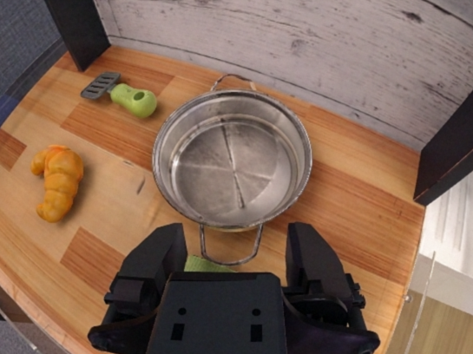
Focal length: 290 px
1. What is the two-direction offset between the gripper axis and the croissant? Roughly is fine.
5 inches left and 1 inch up should do it.
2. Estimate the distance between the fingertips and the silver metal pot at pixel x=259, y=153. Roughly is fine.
Roughly 3 inches.
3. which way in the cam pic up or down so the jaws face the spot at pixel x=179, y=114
The gripper should go up.
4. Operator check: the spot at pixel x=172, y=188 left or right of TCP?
left
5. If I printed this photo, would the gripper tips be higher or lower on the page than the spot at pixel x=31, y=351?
In the photo, the gripper tips appear higher than the spot at pixel x=31, y=351.
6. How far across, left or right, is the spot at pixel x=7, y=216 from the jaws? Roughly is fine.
My estimate is 8 inches left.
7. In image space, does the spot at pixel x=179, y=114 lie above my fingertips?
Yes.
